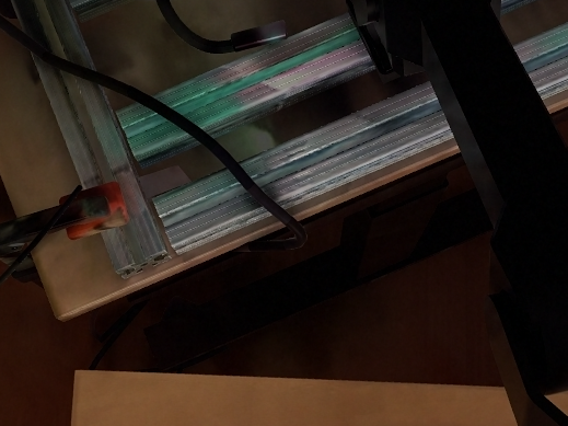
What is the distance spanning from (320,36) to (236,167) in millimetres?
121

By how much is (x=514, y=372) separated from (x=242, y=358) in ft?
3.548

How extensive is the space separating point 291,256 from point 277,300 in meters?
0.138

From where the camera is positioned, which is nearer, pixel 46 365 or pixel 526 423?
pixel 526 423

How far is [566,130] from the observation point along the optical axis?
1.536 m

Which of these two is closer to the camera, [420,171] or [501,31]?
[501,31]

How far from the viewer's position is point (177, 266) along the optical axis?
29.70 inches

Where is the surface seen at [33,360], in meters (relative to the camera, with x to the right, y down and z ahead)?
(-0.365, 0.215, 1.479)

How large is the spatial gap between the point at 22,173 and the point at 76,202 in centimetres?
9.4

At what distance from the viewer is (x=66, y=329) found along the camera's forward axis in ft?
4.882

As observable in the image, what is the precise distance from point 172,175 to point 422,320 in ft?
2.619

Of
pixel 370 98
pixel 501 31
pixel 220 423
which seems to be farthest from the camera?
pixel 370 98

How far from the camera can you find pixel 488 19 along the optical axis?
0.557 m

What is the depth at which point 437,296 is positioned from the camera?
4.877 ft

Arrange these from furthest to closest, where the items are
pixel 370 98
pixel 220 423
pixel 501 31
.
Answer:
pixel 370 98, pixel 220 423, pixel 501 31

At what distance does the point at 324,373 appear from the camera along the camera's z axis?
1466 millimetres

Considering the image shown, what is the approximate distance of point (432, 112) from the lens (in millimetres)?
746

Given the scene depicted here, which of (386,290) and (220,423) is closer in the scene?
(220,423)

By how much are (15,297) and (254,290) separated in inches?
14.80

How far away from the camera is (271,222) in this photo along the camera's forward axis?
75.9cm

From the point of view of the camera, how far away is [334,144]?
0.741 metres

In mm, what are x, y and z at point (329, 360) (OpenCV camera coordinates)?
(66, 212, 1470)

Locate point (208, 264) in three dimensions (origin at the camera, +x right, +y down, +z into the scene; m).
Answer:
(-0.058, 0.040, 0.789)
